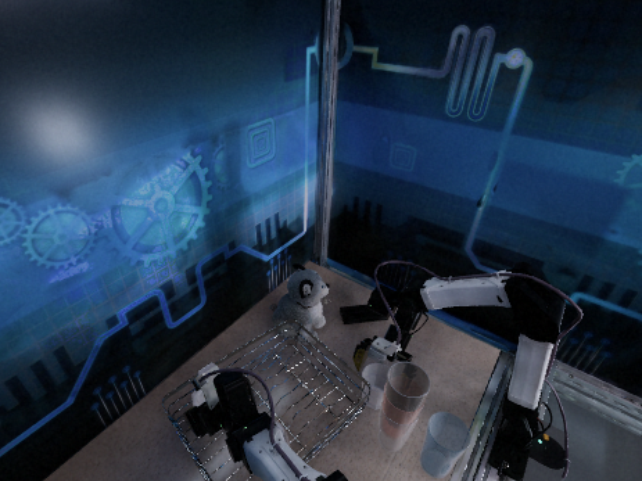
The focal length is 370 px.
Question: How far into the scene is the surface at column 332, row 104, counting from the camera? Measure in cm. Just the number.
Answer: 113.1

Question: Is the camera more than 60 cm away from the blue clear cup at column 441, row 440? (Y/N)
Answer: Y

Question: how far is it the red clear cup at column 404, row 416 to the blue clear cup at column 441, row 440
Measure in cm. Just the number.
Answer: 17.0

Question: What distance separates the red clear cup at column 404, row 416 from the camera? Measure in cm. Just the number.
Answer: 76.1

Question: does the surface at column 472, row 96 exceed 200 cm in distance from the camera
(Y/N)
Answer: N

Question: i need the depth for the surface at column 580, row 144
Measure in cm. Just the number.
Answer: 85.5

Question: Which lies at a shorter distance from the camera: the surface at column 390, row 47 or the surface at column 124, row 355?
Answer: surface at column 124, row 355

